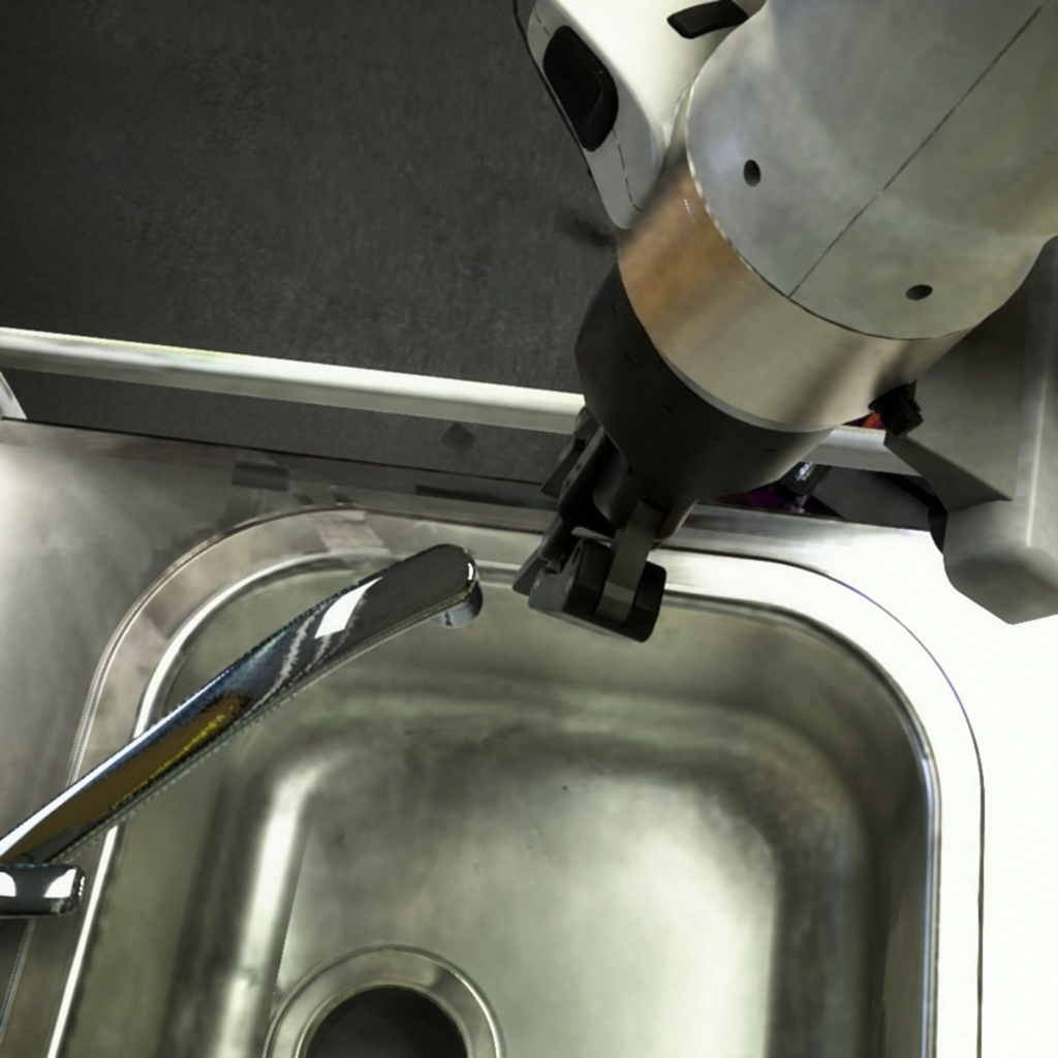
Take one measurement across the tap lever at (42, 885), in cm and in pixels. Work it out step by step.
Real size ~ 1.9 cm
Edges: (42, 863), (43, 917)
Apparent size = sqrt((43 - 42)**2 + (917 - 863)**2) = 54 px
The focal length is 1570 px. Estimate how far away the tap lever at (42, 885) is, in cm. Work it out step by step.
Depth = focal length * real size / apparent size = 1570 * 1.9 / 54 = 55.2 cm
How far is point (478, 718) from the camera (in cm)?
83.9
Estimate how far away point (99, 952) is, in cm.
65.8
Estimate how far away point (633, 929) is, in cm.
79.9
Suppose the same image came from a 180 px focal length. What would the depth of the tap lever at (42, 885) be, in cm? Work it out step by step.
Depth = focal length * real size / apparent size = 180 * 1.9 / 54 = 6.3 cm
